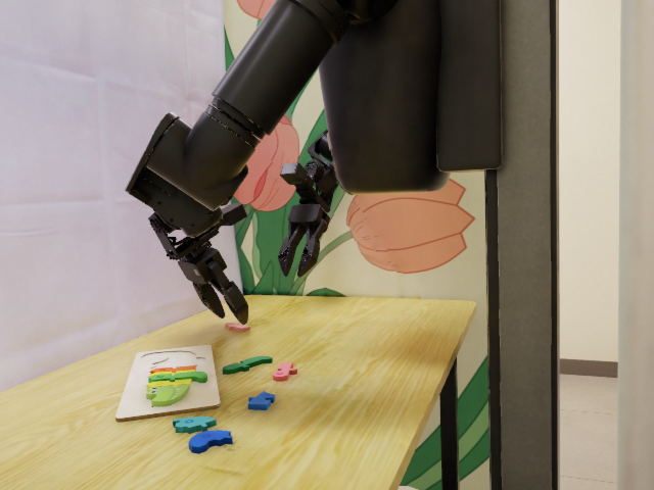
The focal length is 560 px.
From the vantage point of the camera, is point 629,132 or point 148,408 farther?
point 148,408

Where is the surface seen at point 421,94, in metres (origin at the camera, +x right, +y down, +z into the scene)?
(0.129, -0.206, 0.765)

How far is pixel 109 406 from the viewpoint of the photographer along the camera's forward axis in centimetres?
74.3

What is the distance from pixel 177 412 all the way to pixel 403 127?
479mm

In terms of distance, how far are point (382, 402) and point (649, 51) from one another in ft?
1.916

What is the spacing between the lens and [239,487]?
1.723ft

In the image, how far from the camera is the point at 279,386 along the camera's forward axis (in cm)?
79.2

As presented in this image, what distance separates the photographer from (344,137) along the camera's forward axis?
2.628 ft

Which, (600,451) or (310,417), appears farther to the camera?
(600,451)

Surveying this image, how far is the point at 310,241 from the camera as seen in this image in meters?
1.259

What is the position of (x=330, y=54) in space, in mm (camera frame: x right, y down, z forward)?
(5, -264, 777)

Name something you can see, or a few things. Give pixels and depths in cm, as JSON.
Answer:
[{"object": "wooden crocodile puzzle board", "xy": [206, 397], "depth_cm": 74.4}]

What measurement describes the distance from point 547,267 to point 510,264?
0.159ft

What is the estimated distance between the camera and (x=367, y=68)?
0.754 meters

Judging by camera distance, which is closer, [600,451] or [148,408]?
[148,408]

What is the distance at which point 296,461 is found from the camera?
569 millimetres

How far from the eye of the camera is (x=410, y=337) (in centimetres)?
101.7

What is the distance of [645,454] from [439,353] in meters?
0.706
